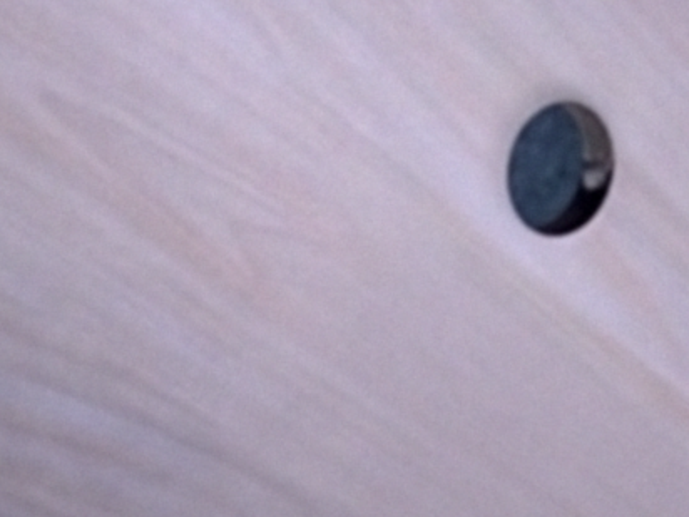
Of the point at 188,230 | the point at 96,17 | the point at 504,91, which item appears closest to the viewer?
the point at 96,17

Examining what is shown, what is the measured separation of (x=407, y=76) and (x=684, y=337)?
0.167m

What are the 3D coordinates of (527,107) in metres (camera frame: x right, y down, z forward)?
(0.063, -0.052, 0.488)

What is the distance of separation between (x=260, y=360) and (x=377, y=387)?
47 millimetres

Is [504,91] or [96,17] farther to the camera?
[504,91]

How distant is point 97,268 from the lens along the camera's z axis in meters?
0.418

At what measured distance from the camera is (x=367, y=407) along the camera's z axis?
47.6 centimetres

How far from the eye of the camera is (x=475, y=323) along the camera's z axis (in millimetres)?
493

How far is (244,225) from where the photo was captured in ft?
1.445

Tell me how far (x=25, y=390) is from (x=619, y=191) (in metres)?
0.228

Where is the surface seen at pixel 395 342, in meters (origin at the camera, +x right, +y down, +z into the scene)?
(0.017, 0.028, 0.477)

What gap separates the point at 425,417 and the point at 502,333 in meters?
0.041

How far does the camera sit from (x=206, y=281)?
437 millimetres

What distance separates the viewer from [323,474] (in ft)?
1.547

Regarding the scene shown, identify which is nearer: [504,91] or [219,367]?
[219,367]

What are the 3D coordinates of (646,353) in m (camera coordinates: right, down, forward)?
(0.116, 0.037, 0.536)

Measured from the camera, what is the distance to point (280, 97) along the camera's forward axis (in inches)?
17.28

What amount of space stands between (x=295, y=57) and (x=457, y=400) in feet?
0.449

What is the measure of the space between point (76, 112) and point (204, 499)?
131 mm

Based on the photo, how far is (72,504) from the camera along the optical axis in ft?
1.402

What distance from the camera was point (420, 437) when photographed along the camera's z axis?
0.489 meters

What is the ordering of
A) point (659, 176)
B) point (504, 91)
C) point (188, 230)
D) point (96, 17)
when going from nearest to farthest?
point (96, 17)
point (188, 230)
point (504, 91)
point (659, 176)

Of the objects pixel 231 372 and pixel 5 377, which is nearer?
pixel 5 377
